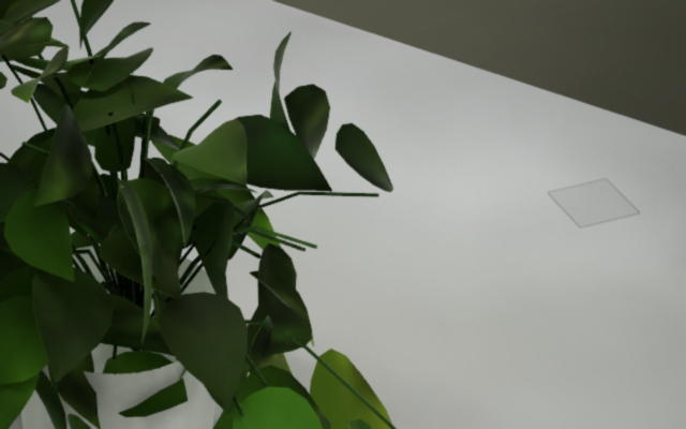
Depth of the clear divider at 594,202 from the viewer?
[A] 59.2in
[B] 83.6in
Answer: [A] 59.2in
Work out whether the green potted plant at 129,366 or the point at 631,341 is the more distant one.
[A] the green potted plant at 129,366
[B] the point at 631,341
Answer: [B] the point at 631,341
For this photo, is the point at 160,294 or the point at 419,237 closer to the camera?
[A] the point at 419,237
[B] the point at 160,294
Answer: [B] the point at 160,294
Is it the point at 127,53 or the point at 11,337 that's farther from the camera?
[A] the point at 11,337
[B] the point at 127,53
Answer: [B] the point at 127,53
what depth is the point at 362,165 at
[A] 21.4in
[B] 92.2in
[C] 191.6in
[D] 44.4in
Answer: [D] 44.4in
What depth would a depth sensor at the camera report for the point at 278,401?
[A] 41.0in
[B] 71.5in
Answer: [A] 41.0in
